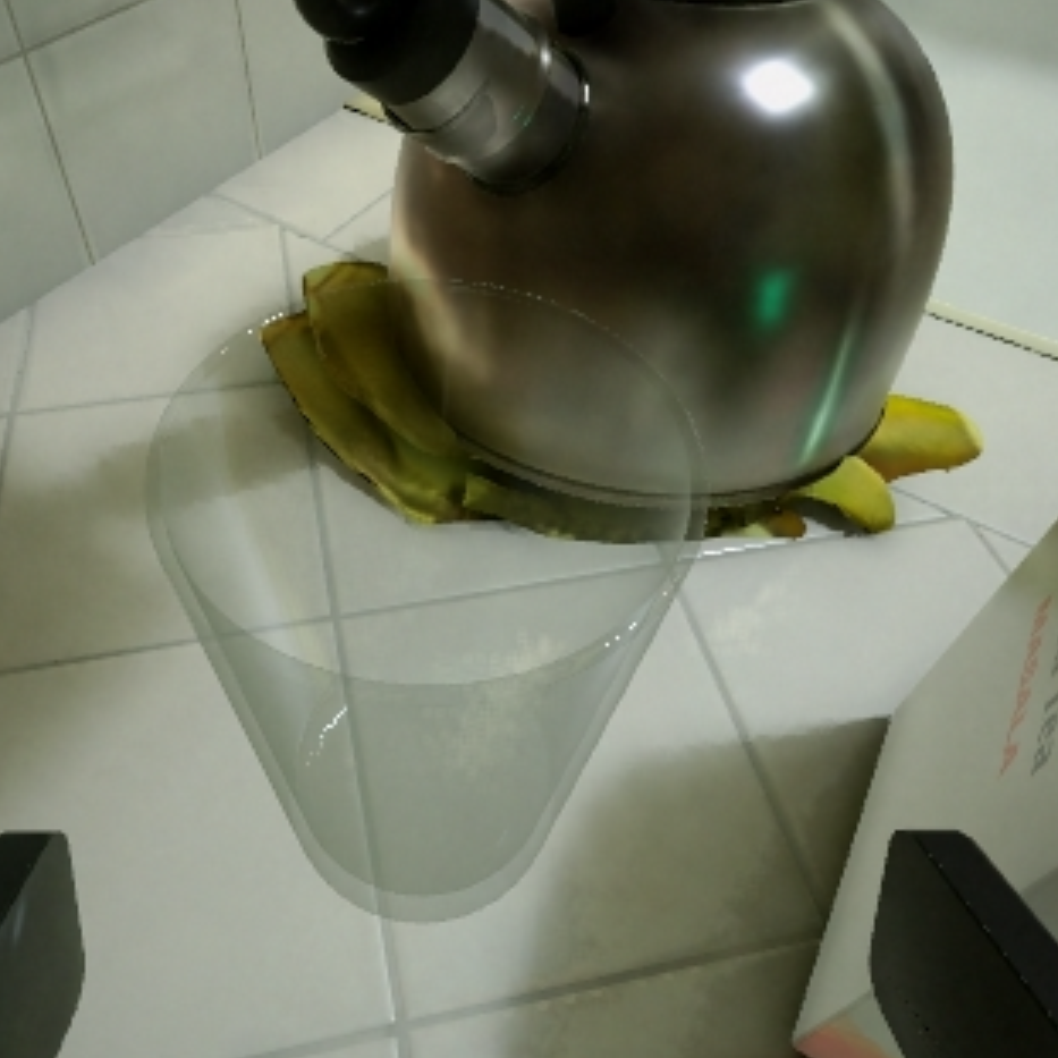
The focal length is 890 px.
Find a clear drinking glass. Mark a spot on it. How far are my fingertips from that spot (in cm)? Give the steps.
Where the fingertips would meet: pixel (473, 819), depth ~ 10.7 cm
Clear drinking glass: pixel (406, 454), depth ~ 19.5 cm
Ahead = object depth - fingertip depth = 19.5 - 10.7 = 8.8 cm
Right of the fingertips ~ -1.0 cm
Down from the fingertips ~ -4.4 cm
Total distance = sqrt(ahead**2 + right**2 + down**2) = sqrt(8.8**2 + (-1.0)**2 + (-4.4)**2) = 9.9 cm
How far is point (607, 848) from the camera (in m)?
0.23
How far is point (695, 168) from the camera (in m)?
0.23
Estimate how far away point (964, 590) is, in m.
0.28
